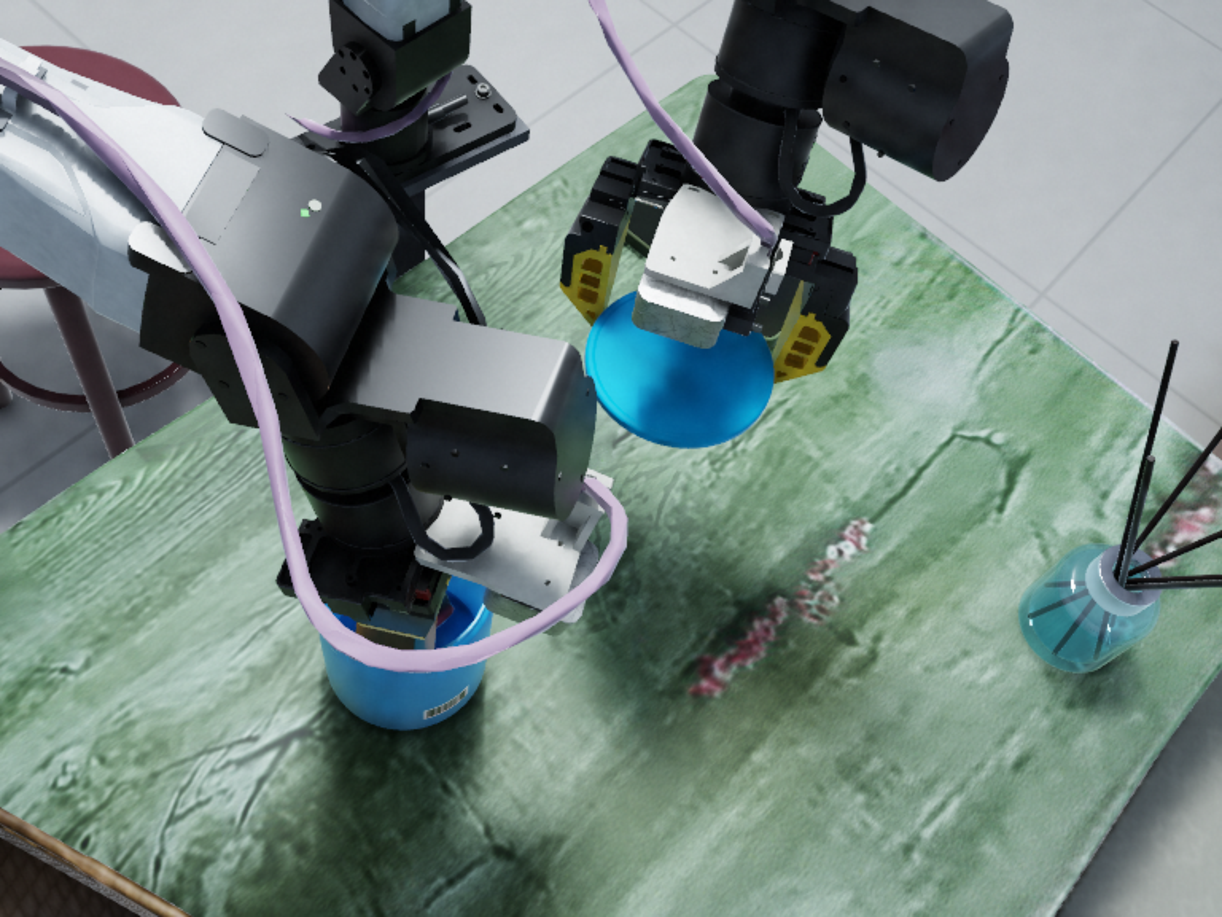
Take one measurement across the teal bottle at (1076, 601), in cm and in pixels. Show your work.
True size ~ 6.5 cm
Edge pixels: (1048, 569), (1121, 652)
Size in the image = sqrt((1121 - 1048)**2 + (652 - 569)**2) = 111 px
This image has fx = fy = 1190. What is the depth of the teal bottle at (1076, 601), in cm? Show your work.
Distance from the camera = focal length * true size / size in the image = 1190 * 6.5 / 111 = 69.7 cm
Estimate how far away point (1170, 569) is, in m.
0.822
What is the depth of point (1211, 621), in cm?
80.7
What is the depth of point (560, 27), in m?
2.079
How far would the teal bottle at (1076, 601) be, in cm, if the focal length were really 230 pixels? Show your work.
Distance from the camera = focal length * true size / size in the image = 230 * 6.5 / 111 = 13.5 cm
